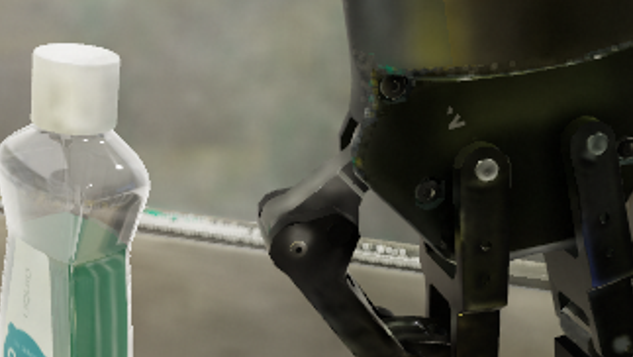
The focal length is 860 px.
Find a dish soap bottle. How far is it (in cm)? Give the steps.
Position in the image: (49, 322)
Edges: (0, 303), (130, 304)
Size in the image = √((130 - 0)² + (304 - 303)²) = 130 px
Physical size ≈ 4.0 cm
Depth = focal length · physical size / size in the image = 860 · 4.0 / 130 = 26.5 cm
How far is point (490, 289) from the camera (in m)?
0.210
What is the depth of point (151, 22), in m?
0.385
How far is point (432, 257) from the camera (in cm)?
23.1
